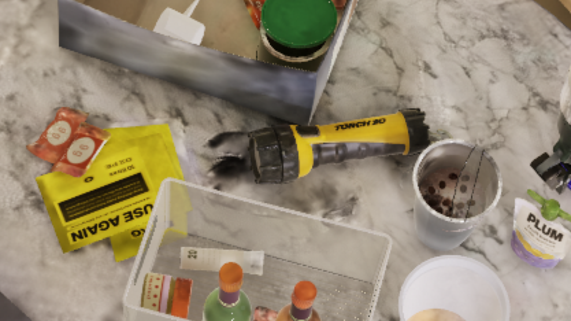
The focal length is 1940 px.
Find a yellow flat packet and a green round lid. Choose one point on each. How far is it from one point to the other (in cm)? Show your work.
Yellow flat packet: pixel (111, 185), depth: about 218.3 cm
Green round lid: pixel (301, 21), depth: about 224.0 cm
Offset across the image: about 28.1 cm
Depth offset = 224.0 - 218.3 = 5.7 cm
Straight-line distance = sqrt(offset across the image^2 + depth offset^2) = sqrt(28.1^2 + 5.7^2) = 28.7 cm
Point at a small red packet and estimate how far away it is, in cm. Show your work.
Position in the image: (59, 139)
Edge pixels: (38, 157), (73, 108)
Span in the image = sqrt((73 - 38)^2 + (157 - 108)^2) = 60 px
Actual span: about 7.2 cm
Depth = focal length * actual span / span in the image = 1940 * 7.2 / 60 = 232.8 cm
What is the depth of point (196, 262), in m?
2.12
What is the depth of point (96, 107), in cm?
223.6
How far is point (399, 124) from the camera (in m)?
2.21
